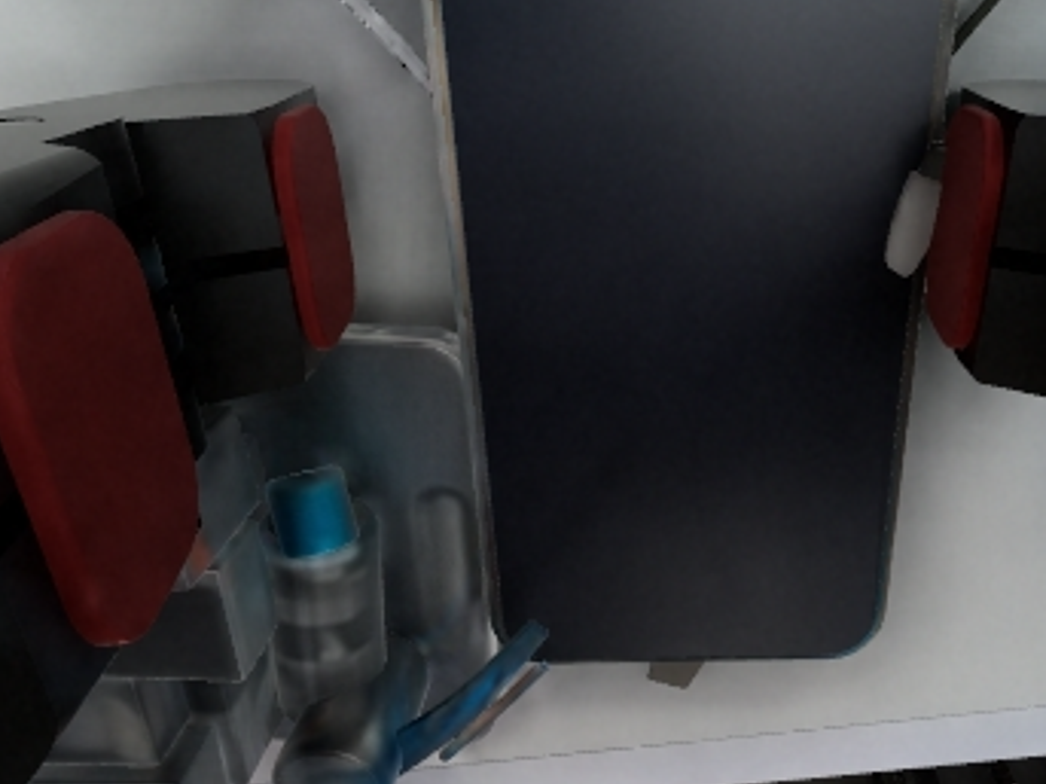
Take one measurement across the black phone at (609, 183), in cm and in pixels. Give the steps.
Physical size ≈ 7.9 cm
Edge pixels: (442, 183), (905, 183)
Size in pixels = 905 - 442 = 463 px
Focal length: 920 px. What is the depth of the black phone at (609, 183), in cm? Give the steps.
Depth = focal length × physical size / size in pixels = 920 × 7.9 / 463 = 15.7 cm
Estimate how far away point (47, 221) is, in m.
0.07
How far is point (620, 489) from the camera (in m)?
0.18
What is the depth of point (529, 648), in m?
0.17
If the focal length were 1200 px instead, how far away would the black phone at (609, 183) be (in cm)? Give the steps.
Depth = focal length × physical size / size in pixels = 1200 × 7.9 / 463 = 20.5 cm
